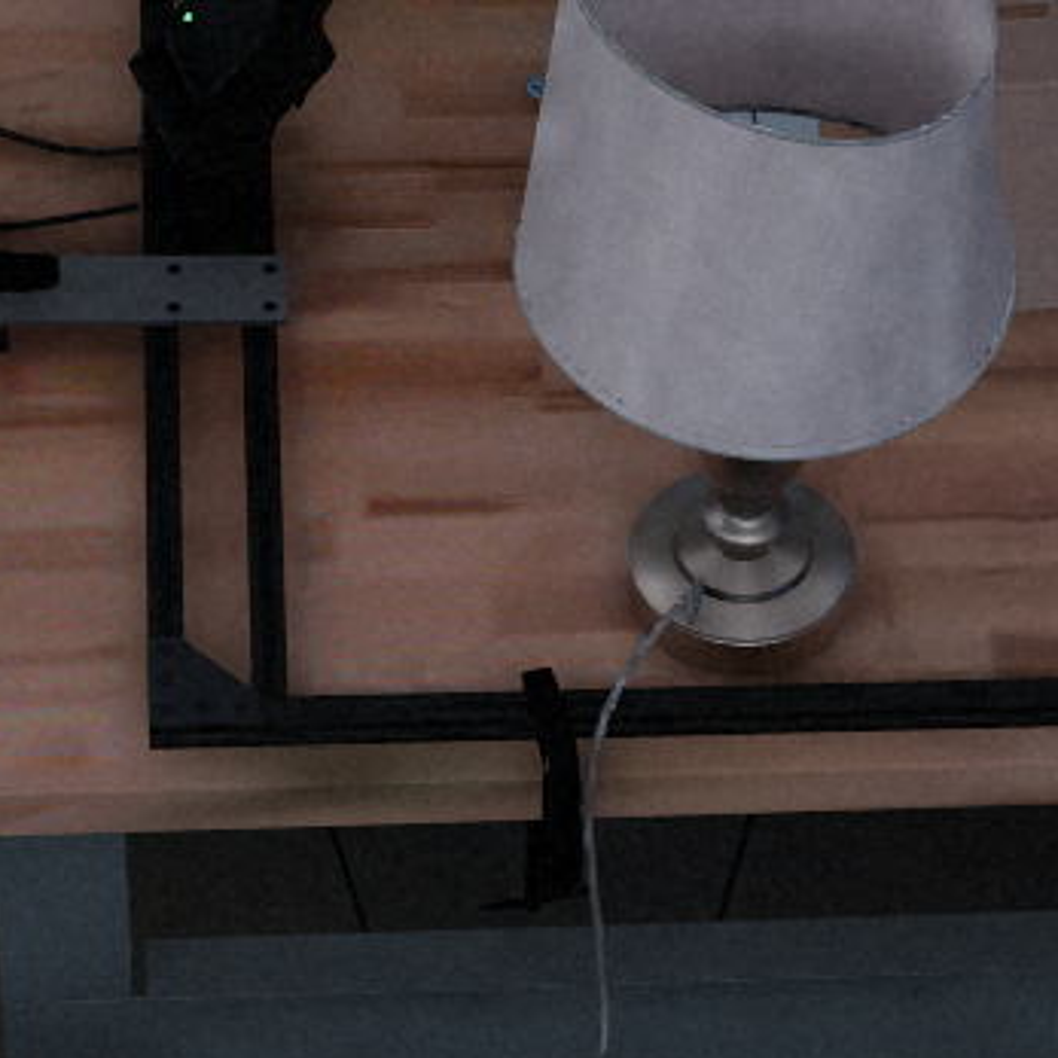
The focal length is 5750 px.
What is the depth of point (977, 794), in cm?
316.0
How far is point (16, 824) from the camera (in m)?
3.119
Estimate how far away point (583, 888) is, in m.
3.268
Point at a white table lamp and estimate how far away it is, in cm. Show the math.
Pixel: (821, 315)
Edges: (537, 338), (1006, 338)
Span in pixels = 1006 − 537 = 469 px
Real span ≈ 24.2 cm
Distance = focal length × real span ÷ span in pixels = 5750 × 24.2 ÷ 469 = 296.7 cm
